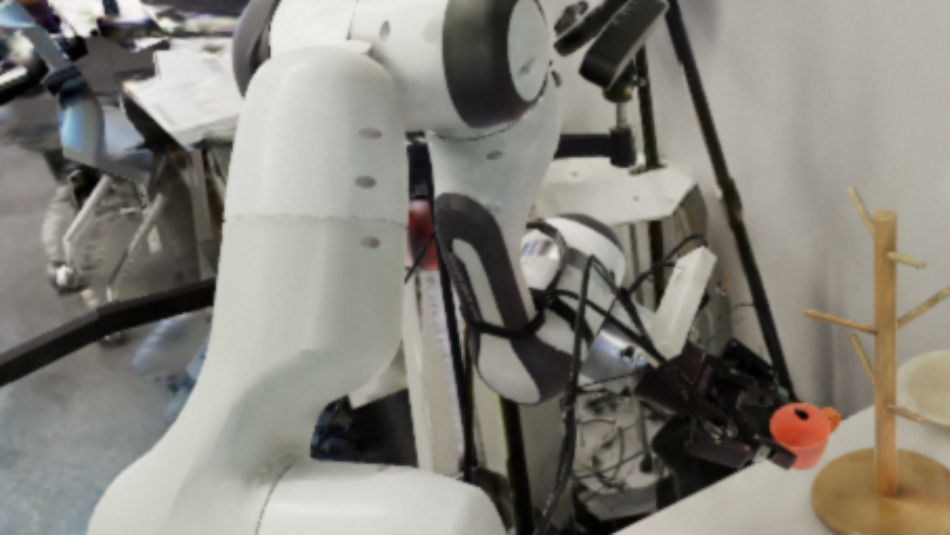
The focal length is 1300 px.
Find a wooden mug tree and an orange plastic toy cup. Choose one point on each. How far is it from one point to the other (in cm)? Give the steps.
Wooden mug tree: at (892, 517), depth: about 137.0 cm
Orange plastic toy cup: at (800, 441), depth: about 130.5 cm
Difference across the image: about 14.3 cm
Depth difference = 137.0 - 130.5 = 6.5 cm
Distance = sqrt(difference across the image^2 + depth difference^2) = sqrt(14.3^2 + 6.5^2) = 15.7 cm
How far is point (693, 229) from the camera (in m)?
2.257
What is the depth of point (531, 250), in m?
1.191
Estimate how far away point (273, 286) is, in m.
0.737
